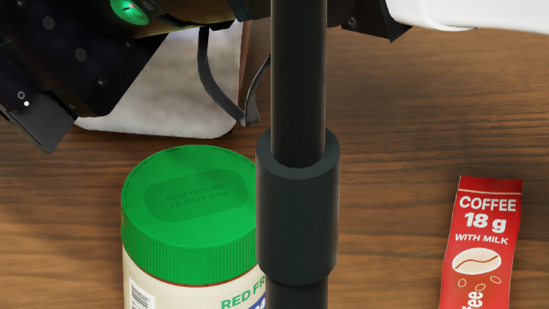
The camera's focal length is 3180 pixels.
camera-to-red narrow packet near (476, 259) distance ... 1.49 meters
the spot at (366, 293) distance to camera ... 1.49 meters
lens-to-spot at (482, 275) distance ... 1.48 meters
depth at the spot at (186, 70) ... 1.53 meters
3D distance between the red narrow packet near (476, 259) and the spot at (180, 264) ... 0.17 meters
